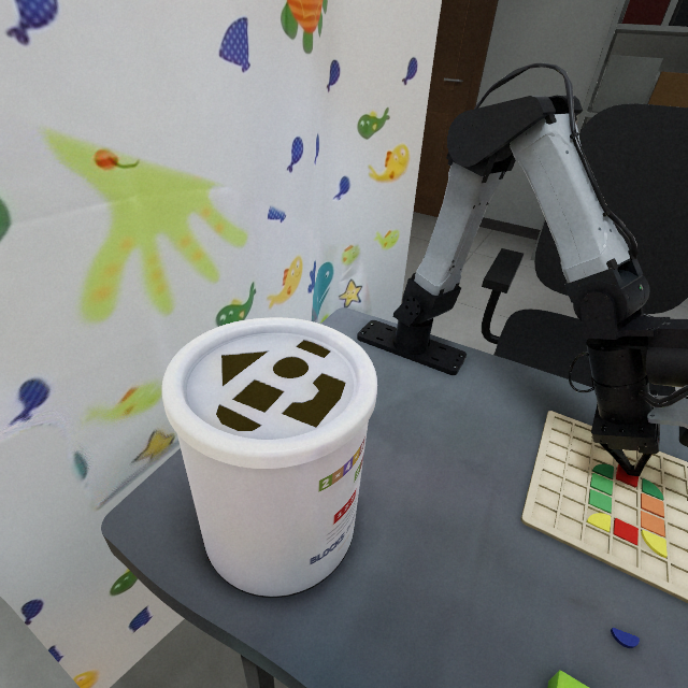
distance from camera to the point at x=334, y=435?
31.4 centimetres
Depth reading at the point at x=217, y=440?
30.2 centimetres
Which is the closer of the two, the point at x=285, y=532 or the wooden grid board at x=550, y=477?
the point at x=285, y=532
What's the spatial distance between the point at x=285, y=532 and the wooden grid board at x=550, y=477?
38.9 centimetres
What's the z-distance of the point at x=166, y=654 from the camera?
100.0 centimetres
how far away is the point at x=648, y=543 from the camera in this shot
49.5 centimetres
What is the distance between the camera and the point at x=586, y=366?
122.8 centimetres
